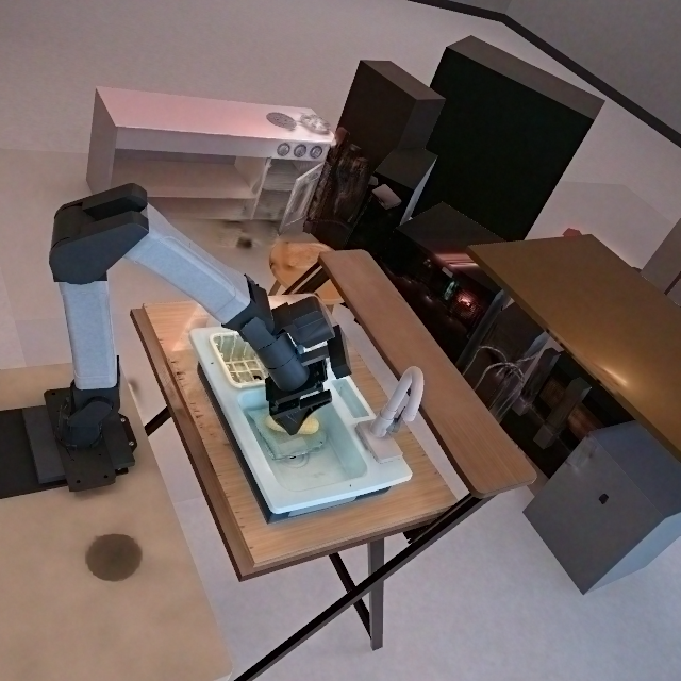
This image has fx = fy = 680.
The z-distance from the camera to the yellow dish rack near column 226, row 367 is 115.5 cm.
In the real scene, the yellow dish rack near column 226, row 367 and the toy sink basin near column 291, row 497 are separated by 26.6 cm, point to point.
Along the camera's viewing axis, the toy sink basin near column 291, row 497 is 100.7 cm out.
